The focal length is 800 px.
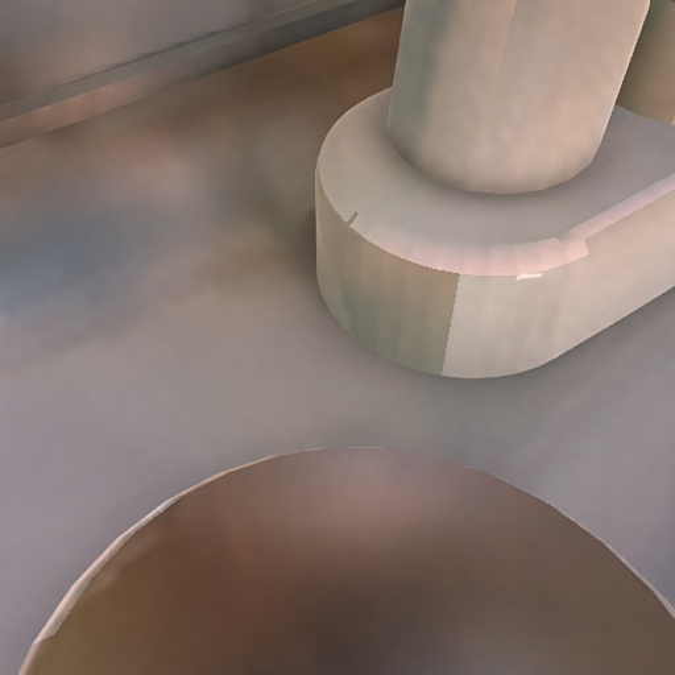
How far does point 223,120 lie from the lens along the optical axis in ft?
0.556

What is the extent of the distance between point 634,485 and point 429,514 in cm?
12.0

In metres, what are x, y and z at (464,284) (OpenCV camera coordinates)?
(0.021, -0.009, 0.134)

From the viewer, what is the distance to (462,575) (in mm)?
69

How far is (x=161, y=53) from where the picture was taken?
0.557 feet

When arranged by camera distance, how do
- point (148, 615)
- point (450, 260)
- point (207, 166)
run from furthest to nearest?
point (207, 166) → point (450, 260) → point (148, 615)

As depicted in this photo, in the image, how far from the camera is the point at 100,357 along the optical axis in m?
0.156

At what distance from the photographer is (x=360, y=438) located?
0.473 ft

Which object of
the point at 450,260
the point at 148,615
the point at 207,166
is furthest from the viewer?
the point at 207,166

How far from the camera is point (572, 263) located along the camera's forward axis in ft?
0.446

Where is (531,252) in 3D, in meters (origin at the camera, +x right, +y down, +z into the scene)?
(0.032, -0.014, 0.134)

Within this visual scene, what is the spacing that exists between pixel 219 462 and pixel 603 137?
9.5 cm

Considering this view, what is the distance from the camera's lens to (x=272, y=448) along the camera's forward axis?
143 millimetres

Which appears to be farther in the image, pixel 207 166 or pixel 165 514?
pixel 207 166

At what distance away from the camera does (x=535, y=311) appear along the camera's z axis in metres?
0.141

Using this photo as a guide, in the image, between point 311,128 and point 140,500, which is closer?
point 140,500

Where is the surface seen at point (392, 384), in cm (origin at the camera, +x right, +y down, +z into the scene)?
(1.0, 0.9, 15.2)

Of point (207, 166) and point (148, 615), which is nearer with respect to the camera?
point (148, 615)

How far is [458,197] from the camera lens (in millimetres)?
142

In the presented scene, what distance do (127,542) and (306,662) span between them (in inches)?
0.82

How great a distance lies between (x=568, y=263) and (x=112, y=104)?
0.322 feet

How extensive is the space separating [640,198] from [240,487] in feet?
0.325
